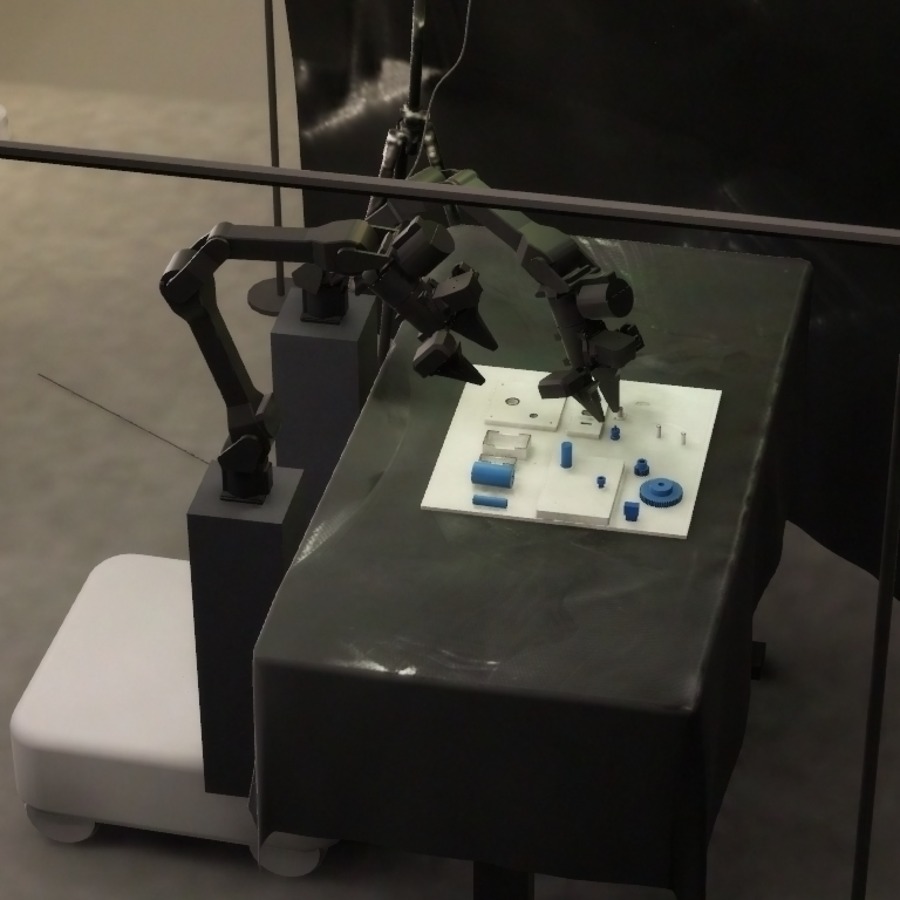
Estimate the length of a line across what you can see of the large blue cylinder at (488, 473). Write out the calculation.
Real size ≈ 6.3 cm
Endpoints: (471, 472), (514, 477)
Apparent size = √((514 − 471)² + (477 − 472)²) = 43 px
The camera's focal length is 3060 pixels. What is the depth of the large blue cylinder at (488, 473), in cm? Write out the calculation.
Distance = focal length × real size ÷ apparent size = 3060 × 6.3 ÷ 43 = 448.3 cm
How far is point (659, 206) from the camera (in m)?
2.988
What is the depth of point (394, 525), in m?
4.361
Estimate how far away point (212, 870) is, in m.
4.867
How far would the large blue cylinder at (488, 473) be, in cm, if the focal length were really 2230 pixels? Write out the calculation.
Distance = focal length × real size ÷ apparent size = 2230 × 6.3 ÷ 43 = 326.7 cm
